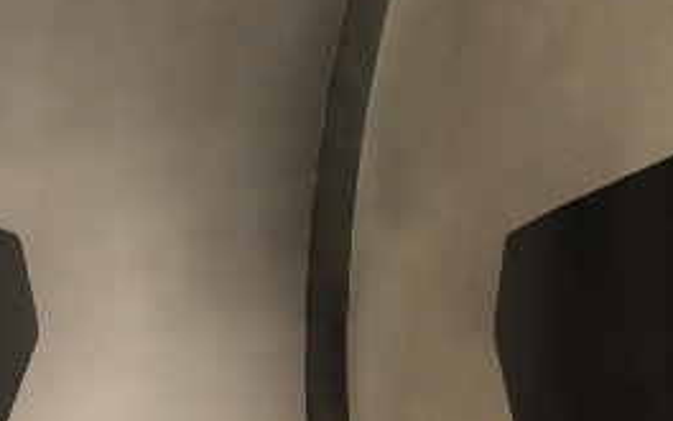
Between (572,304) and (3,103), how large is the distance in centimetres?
7.5

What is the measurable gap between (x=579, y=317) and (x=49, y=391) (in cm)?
7.5

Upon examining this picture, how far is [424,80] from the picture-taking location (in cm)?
10.3

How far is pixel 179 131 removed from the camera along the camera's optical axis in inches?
4.46

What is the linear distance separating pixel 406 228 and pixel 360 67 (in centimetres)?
4.0

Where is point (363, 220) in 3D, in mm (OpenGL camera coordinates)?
(3, -1, -91)

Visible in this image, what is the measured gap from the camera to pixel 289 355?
0.12 metres

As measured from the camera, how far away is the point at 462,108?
0.11 metres

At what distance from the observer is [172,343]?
0.12m

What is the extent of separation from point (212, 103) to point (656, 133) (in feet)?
0.19

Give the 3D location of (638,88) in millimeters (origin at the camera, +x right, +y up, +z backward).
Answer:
(39, 16, -119)

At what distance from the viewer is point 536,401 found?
71 mm

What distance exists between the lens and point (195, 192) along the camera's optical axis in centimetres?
11.4

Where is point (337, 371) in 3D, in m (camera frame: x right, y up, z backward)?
(0.000, -0.012, -0.069)

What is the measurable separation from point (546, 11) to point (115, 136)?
55 millimetres

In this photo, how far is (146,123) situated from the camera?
0.11 meters

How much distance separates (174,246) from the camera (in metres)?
0.11
